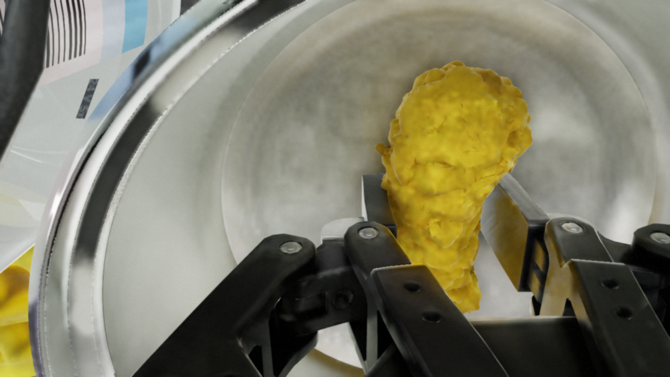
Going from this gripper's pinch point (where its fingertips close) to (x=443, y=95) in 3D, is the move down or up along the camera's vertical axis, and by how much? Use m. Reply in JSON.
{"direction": "up", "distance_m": 0.027}

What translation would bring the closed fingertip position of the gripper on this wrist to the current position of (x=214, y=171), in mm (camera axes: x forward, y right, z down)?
(7, -73, -9)

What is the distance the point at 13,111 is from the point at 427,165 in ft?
0.323

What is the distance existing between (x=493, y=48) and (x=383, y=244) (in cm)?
8.6

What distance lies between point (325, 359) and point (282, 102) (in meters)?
0.103

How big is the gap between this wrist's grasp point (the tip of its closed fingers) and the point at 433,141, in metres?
0.041

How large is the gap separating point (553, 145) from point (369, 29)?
7.4 centimetres

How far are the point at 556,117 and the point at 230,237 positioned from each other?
12.1 cm

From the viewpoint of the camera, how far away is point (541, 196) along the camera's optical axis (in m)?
0.191

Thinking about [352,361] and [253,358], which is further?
[352,361]

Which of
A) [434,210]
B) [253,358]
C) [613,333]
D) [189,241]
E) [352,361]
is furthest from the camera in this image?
[352,361]

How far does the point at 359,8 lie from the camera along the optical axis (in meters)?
0.164

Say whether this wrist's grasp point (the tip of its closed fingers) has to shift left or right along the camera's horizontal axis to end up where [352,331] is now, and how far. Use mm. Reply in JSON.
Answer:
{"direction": "left", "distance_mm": 28}

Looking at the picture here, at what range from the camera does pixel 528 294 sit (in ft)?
0.678

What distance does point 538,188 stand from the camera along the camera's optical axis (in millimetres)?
189

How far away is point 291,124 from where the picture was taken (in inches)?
7.30

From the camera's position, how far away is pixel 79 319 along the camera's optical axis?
0.112 m

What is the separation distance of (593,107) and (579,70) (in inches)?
0.56

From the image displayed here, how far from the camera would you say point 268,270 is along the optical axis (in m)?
0.114

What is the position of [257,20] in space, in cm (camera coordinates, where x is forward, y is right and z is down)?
(8.7, -1.3, -2.7)

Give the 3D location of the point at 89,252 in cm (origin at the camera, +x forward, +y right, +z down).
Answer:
(10.6, -4.9, 1.3)

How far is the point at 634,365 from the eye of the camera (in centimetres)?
8.0

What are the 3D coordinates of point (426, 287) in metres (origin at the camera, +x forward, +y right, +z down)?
(0.100, 0.017, 0.018)

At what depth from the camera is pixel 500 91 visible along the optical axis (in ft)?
0.458

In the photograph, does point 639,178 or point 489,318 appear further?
point 639,178

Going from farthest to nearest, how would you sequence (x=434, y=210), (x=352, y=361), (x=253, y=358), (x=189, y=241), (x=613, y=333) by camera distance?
(x=352, y=361)
(x=189, y=241)
(x=434, y=210)
(x=253, y=358)
(x=613, y=333)

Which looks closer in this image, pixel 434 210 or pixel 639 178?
pixel 434 210
